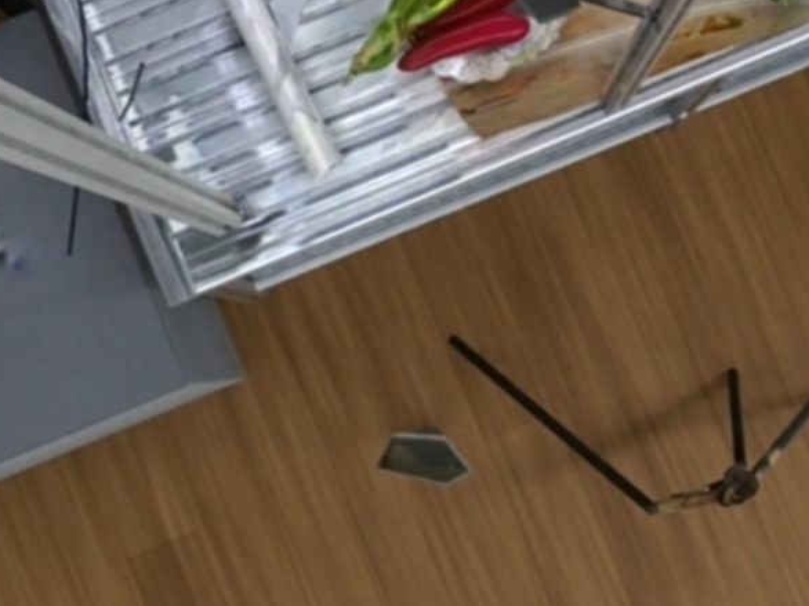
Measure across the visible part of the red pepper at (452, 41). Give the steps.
True size ≈ 15.5 cm
Edges: (401, 56), (529, 20)
Size in the image = √((529 - 401)² + (56 - 20)²) = 133 px
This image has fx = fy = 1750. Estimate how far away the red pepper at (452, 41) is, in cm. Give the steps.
Distance = focal length · true size / size in the image = 1750 · 15.5 / 133 = 203.9 cm
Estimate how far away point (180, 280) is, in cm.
208.9
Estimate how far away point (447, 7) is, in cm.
206.5
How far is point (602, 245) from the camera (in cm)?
284.8
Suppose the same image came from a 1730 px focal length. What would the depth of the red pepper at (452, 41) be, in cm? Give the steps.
Distance = focal length · true size / size in the image = 1730 · 15.5 / 133 = 201.6 cm
